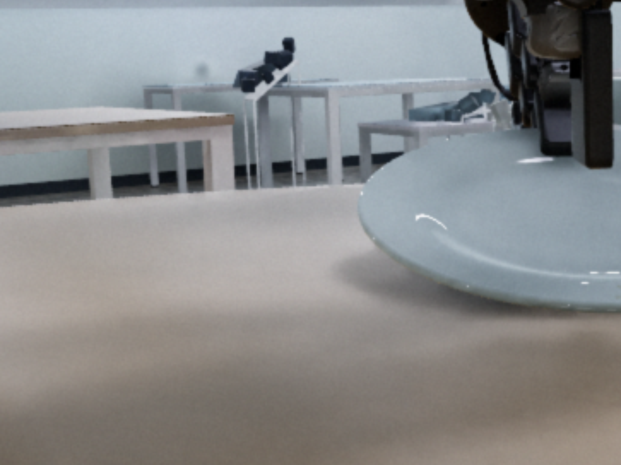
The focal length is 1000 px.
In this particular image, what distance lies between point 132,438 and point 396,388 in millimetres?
56

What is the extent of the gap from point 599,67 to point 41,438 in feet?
0.486

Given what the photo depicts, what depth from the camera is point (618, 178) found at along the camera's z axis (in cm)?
37.1

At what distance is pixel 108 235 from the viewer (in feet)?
1.465

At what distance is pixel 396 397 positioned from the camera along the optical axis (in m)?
0.209

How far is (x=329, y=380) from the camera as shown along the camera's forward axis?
224mm

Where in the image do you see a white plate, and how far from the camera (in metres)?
(615, 245), 0.314 metres

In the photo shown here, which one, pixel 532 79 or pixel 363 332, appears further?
pixel 532 79

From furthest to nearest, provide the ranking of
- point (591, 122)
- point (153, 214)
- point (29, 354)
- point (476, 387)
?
point (153, 214) → point (29, 354) → point (591, 122) → point (476, 387)

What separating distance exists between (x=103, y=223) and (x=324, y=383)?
0.930 feet

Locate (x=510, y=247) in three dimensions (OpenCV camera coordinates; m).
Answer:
(0.064, 0.005, 0.318)

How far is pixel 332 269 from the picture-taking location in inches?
13.68

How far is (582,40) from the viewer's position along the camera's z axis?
0.769ft

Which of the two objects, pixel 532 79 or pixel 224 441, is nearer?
pixel 224 441

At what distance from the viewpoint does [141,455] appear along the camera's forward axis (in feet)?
0.610

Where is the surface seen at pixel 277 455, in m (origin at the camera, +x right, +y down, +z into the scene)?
(-0.006, 0.040, 0.182)

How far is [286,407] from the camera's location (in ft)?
0.680

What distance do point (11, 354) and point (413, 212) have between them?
14.0 centimetres
